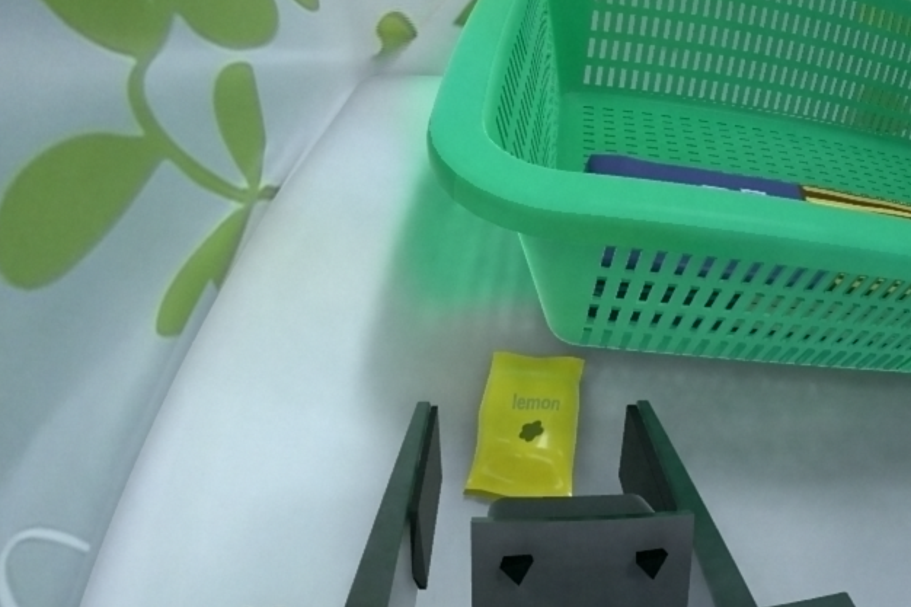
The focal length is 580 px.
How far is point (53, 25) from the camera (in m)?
0.130
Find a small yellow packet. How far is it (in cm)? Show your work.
Location: (508, 449)
Opposite edges: (479, 423), (576, 432)
Size in pixels = √((576 − 479)² + (432 − 423)²) = 97 px
Actual size ≈ 3.4 cm
Depth = focal length × actual size ÷ size in pixels = 580 × 3.4 ÷ 97 = 20.3 cm
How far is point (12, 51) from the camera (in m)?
0.116
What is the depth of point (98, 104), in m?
0.159
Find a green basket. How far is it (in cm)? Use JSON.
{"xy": [523, 34], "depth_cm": 22.5}
